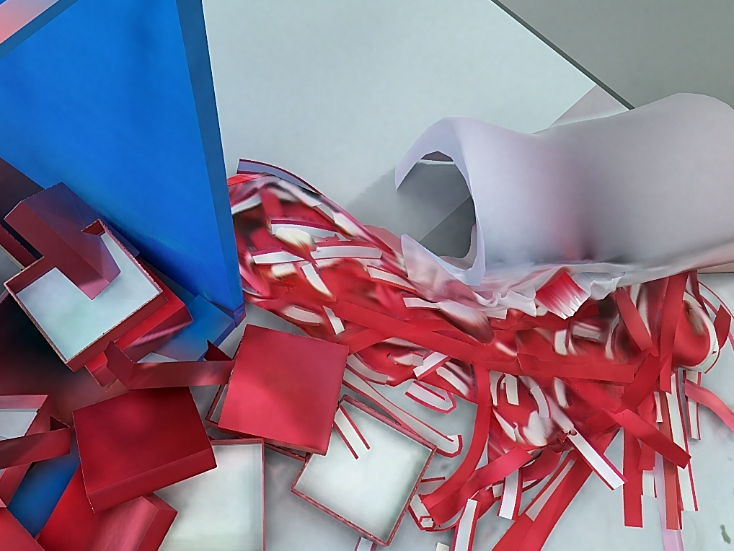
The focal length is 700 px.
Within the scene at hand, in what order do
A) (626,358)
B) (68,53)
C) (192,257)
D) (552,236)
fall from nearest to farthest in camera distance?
1. (68,53)
2. (552,236)
3. (192,257)
4. (626,358)

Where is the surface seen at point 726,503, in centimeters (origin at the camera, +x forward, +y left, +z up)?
(61.5, -31.1, -19.7)

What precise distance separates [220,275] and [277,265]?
112mm

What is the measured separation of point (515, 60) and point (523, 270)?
36.1 cm

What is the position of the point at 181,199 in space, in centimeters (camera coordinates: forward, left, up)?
(44.8, 12.0, 4.9)

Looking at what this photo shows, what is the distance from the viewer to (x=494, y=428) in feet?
1.987

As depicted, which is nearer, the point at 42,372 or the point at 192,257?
the point at 192,257

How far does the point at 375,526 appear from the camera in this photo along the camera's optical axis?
573 millimetres

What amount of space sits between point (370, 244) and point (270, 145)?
167 millimetres

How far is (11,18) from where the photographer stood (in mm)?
219

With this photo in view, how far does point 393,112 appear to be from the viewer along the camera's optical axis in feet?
2.433

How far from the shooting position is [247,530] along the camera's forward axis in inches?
21.24

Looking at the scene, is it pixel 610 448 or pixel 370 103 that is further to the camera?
pixel 370 103

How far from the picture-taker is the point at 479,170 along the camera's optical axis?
479mm

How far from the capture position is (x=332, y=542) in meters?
0.566

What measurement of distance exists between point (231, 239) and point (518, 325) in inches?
10.69

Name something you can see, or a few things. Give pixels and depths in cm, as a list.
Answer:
- red box lid (365,505): 57.9 cm
- pale curled sheet (623,174): 60.0 cm

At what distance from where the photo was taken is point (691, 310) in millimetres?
659
